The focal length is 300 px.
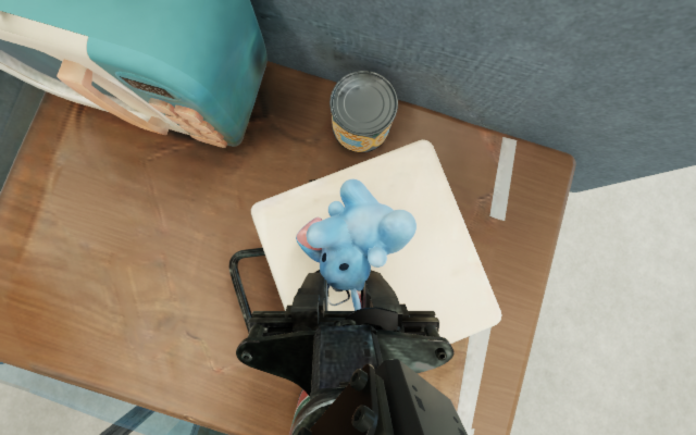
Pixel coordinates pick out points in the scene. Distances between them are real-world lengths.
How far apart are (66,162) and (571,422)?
1.367m

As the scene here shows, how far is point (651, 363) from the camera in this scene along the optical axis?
96.2cm

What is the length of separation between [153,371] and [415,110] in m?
0.394

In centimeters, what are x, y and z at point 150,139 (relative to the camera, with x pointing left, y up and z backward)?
(21.8, 8.6, -33.3)

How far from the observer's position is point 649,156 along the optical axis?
303 mm

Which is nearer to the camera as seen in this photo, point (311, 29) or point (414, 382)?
point (414, 382)

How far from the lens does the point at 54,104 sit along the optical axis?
33.5 cm

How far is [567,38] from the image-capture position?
8.02 inches

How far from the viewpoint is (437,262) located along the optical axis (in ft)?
0.738

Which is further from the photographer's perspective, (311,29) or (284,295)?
(311,29)

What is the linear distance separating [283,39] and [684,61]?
0.311 m

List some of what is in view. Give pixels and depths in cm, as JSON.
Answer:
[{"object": "blue elephant", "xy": [383, 227], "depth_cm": 16.6}, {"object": "tin can", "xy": [357, 109], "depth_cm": 28.7}, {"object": "drawer", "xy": [259, 251], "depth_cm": 28.1}]

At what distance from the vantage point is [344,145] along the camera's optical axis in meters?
0.329

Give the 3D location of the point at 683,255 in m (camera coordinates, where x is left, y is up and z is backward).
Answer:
(-1.107, -0.124, -0.997)

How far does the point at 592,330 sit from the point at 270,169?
1154mm

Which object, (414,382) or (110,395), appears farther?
(110,395)

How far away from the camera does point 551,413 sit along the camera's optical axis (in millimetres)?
943

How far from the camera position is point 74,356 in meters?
0.310
